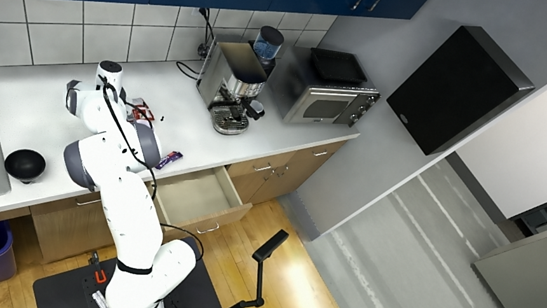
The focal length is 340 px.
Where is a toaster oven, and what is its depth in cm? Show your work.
Position in the image: (311, 91)
Opposite edges: (266, 83), (377, 90)
Size in pixels = sqrt((377 - 266)^2 + (90 - 83)^2) = 111 px
Real size ≈ 58.0 cm
Depth = focal length * real size / size in pixels = 340 * 58.0 / 111 = 177.7 cm
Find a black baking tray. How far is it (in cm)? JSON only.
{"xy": [335, 68], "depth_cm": 176.5}
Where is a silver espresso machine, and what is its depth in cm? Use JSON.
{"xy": [232, 63], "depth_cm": 144.4}
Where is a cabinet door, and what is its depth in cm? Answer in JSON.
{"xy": [79, 237], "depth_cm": 171.8}
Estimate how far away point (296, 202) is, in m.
2.668
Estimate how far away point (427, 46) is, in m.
1.625
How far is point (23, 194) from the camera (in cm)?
118.8
